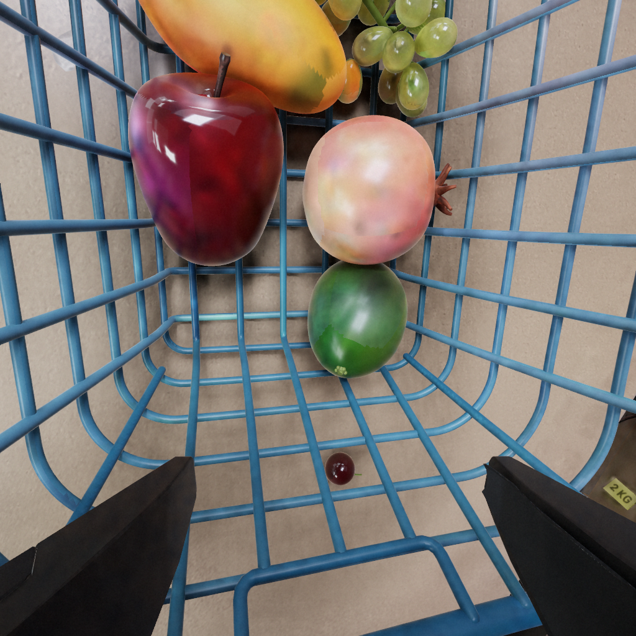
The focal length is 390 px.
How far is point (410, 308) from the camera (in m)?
0.287
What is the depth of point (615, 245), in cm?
14.5
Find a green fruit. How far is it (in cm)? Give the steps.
Position in the image: (348, 336)
Edge pixels: (307, 317), (406, 323)
Apparent span = sqrt((406 - 307)**2 + (323 - 317)**2) = 99 px
Actual span ~ 5.5 cm
Distance = focal length * actual span / apparent span = 390 * 5.5 / 99 = 21.7 cm
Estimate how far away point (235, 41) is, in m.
0.170
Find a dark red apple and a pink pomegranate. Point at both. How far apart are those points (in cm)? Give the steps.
Dark red apple: pixel (186, 136), depth ~ 15.3 cm
Pink pomegranate: pixel (389, 206), depth ~ 18.2 cm
Difference in the image plane ~ 8.7 cm
Depth difference = 18.2 - 15.3 = 2.9 cm
Straight-line distance = sqrt(difference in the image plane**2 + depth difference**2) = sqrt(8.7**2 + 2.9**2) = 9.2 cm
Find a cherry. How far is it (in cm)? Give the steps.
Position in the image: (335, 467)
Edge pixels: (331, 455), (348, 482)
Apparent span = sqrt((348 - 331)**2 + (482 - 455)**2) = 32 px
Actual span ~ 2.2 cm
Distance = focal length * actual span / apparent span = 390 * 2.2 / 32 = 26.8 cm
